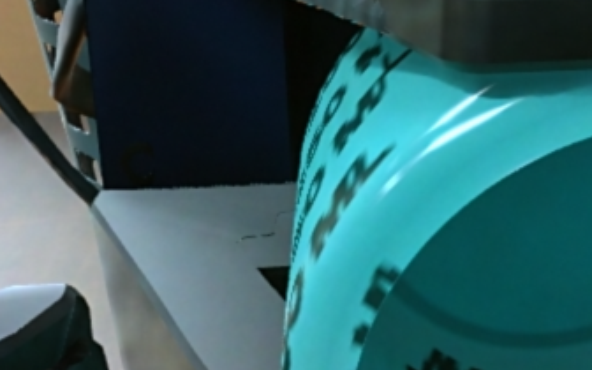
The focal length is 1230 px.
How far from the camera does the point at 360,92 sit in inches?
2.39

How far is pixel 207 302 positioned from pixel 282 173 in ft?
0.09

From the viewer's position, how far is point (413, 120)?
0.165ft

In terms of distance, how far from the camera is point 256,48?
0.12m

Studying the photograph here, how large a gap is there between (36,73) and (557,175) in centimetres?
80.4

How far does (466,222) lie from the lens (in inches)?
3.13

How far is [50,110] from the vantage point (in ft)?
2.83

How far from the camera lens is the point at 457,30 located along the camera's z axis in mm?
45

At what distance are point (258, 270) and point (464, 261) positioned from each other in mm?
30

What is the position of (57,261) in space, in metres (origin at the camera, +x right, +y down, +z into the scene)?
(-0.123, 0.039, 0.646)

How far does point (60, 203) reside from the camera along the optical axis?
715 millimetres

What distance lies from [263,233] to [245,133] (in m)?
0.01

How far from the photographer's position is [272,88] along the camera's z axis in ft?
0.41

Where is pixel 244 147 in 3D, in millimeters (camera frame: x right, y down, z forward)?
(-5, -4, 126)

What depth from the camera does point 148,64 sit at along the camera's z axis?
12.3 centimetres

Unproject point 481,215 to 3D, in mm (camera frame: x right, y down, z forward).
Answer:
(12, 2, 79)
